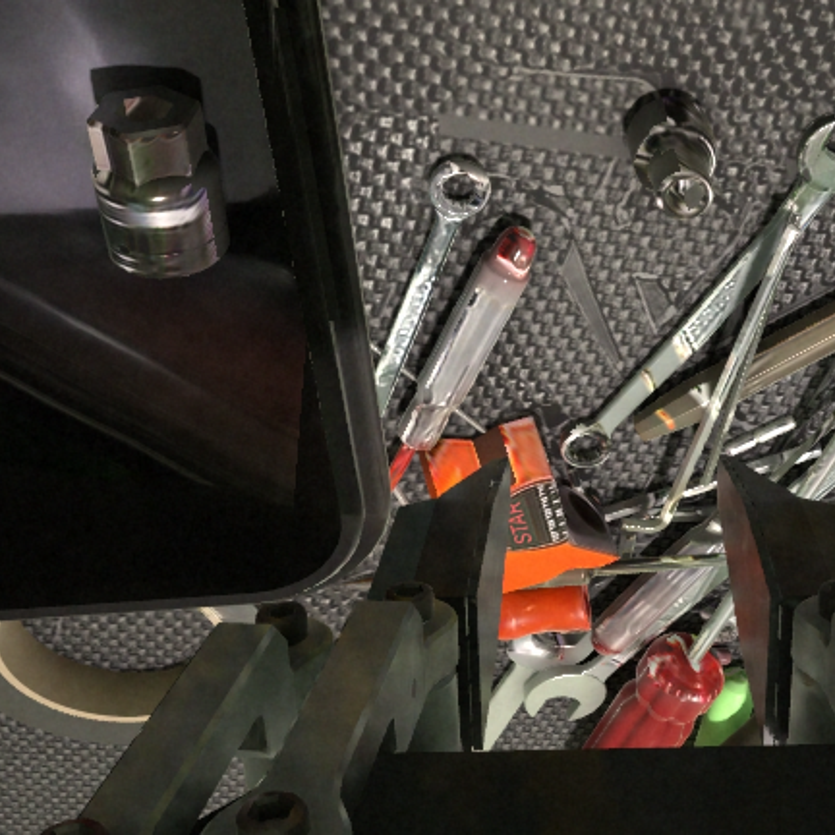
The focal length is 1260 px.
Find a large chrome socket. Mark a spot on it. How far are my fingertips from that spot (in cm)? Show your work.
Where the fingertips would meet: pixel (613, 477), depth ≈ 20.1 cm
Large chrome socket: pixel (151, 143), depth ≈ 29.2 cm
Ahead = object depth - fingertip depth = 29.2 - 20.1 = 9.1 cm
Right of the fingertips ≈ -10.5 cm
Down from the fingertips ≈ -7.3 cm
Straight-line distance = sqrt(ahead^2 + right^2 + down^2) = sqrt(9.1^2 + (-10.5)^2 + (-7.3)^2) = 15.7 cm
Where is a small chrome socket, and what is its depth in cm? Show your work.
Location: (669, 138)
Edges: (634, 172), (716, 145)
Size in pixels = sqrt((716 - 634)^2 + (172 - 145)^2) = 86 px
True size ≈ 2.2 cm
Distance = focal length * true size / size in pixels = 1260 * 2.2 / 86 = 32.2 cm
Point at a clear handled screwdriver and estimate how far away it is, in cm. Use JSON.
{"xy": [443, 372], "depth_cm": 36.6}
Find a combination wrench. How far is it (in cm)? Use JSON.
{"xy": [812, 169], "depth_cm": 34.2}
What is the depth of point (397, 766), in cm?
10.9
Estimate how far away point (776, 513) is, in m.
0.163
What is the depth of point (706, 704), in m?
0.459
